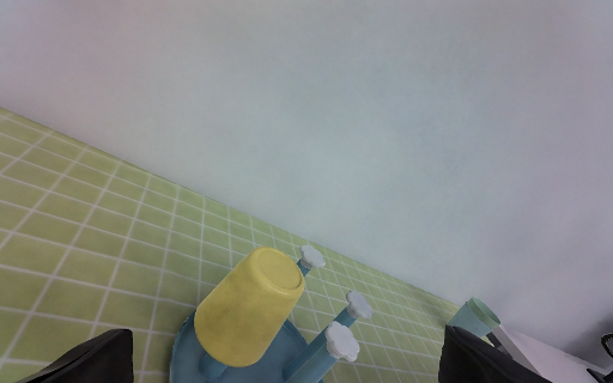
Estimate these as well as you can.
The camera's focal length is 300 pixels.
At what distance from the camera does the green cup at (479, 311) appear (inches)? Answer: Somewhere near 25.9 in.
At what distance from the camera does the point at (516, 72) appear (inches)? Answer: Somewhere near 21.9 in.
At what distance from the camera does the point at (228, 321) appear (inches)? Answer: Somewhere near 9.4 in.
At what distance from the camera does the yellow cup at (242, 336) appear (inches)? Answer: Somewhere near 9.4 in.
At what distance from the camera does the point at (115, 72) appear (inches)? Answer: Somewhere near 16.6 in.
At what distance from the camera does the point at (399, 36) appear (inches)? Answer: Somewhere near 18.9 in.
